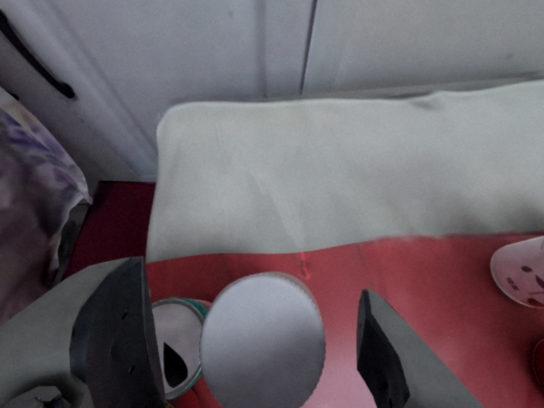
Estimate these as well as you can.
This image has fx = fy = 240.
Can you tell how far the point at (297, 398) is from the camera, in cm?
7 centimeters
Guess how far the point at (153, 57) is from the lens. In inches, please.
14 inches
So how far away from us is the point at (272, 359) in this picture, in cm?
8 centimeters
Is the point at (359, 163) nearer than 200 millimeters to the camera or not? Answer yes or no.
No
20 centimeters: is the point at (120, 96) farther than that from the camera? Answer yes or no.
Yes
